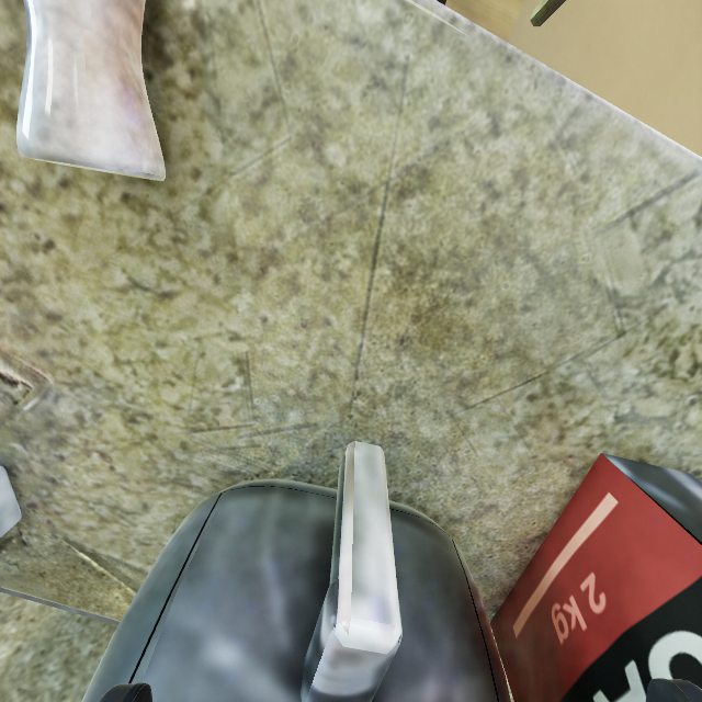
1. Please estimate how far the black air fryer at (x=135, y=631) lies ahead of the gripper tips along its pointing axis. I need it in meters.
Around 0.107 meters forward.
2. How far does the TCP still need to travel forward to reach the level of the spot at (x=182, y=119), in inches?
The spot at (x=182, y=119): 6.6 inches.
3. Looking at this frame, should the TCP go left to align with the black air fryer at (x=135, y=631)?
Yes
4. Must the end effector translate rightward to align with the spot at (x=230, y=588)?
No
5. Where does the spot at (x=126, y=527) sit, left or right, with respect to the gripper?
Should be left.
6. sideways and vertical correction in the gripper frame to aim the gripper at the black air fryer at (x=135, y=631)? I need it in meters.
Go 0.130 meters left and 0.112 meters down.
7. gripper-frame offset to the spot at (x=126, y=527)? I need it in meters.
It's 0.230 meters left, 0.150 meters down and 0.252 meters forward in the gripper's frame.
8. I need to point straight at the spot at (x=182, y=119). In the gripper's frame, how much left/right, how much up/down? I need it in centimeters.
Shift 11.1 centimeters left and 18.1 centimeters up.
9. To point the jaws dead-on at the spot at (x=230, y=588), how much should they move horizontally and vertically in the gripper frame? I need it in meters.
Go 0.078 meters left and 0.093 meters down.
